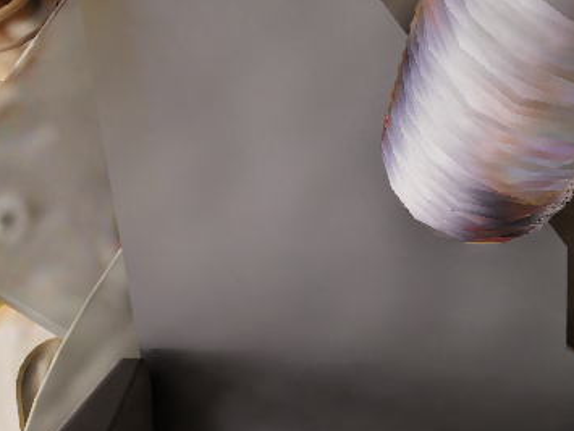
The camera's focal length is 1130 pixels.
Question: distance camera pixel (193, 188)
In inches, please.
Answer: The camera is 5.3 inches from pixel (193, 188).

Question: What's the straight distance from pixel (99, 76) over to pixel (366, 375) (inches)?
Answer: Approximately 1.9 inches.

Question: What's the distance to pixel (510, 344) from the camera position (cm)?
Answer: About 13.5 centimetres from the camera.

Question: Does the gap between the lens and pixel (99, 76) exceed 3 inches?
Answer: yes

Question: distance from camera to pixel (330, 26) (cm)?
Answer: Roughly 12.9 centimetres from the viewpoint.

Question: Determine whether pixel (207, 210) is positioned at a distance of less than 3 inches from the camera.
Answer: no

